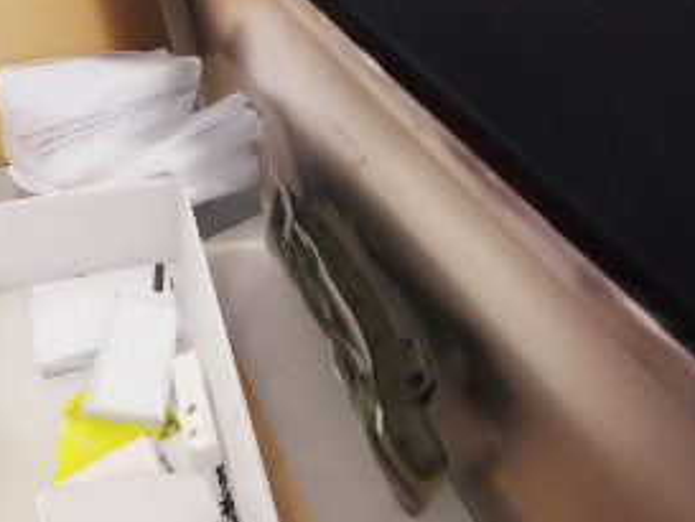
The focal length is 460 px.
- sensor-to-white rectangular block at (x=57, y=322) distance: 0.402 m.
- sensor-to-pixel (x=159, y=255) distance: 0.478 m.
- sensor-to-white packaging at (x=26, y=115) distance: 0.518 m.
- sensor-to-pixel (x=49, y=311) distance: 0.408 m.
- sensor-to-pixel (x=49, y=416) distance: 0.364 m.
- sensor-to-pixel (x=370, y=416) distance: 0.296 m.
